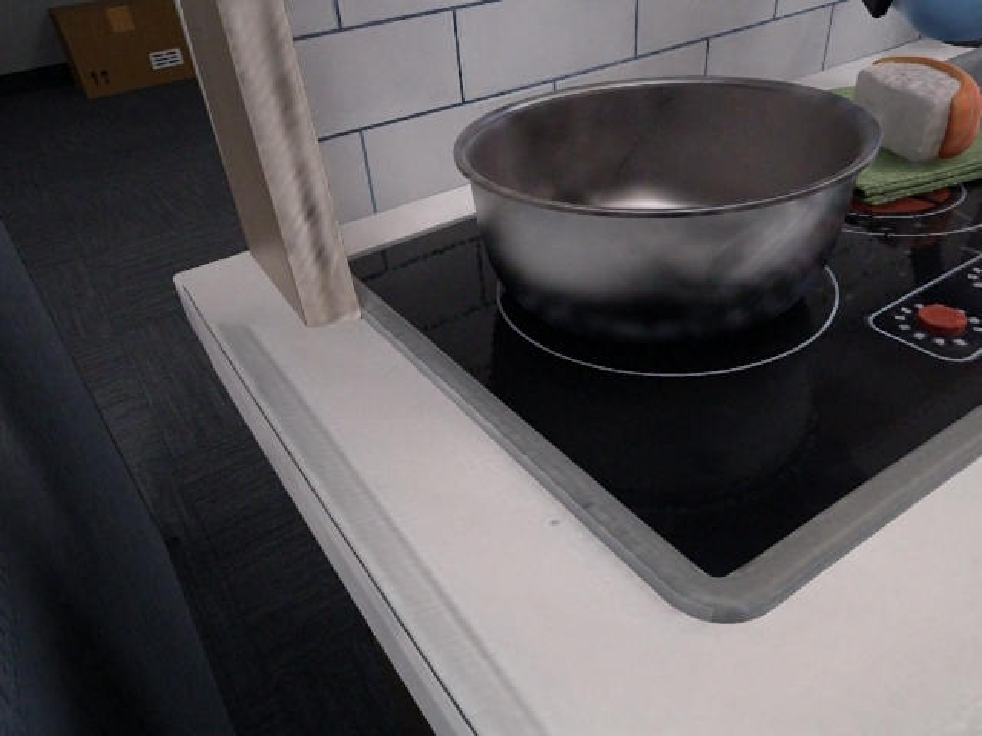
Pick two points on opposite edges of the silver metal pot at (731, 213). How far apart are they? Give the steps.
True size ≈ 9.7 cm
Edge pixels: (475, 210), (848, 210)
Size in pixels = 848 − 475 = 373 px
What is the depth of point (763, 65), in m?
0.408
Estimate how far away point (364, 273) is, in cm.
26.1
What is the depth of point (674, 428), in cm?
17.9
